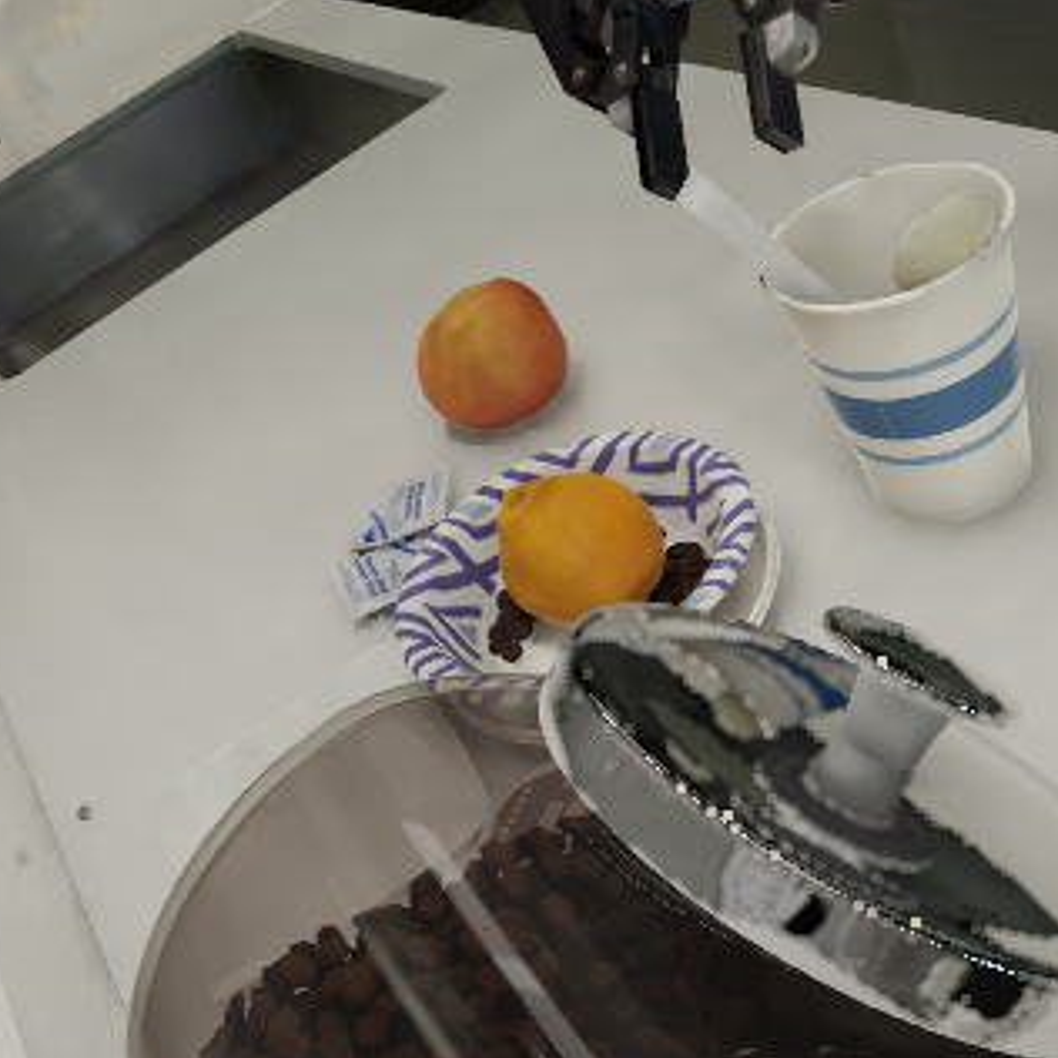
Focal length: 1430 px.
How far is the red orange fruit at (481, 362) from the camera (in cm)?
70.5
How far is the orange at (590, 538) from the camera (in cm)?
55.5
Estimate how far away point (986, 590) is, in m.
0.511
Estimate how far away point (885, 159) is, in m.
0.768
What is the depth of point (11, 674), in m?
0.744
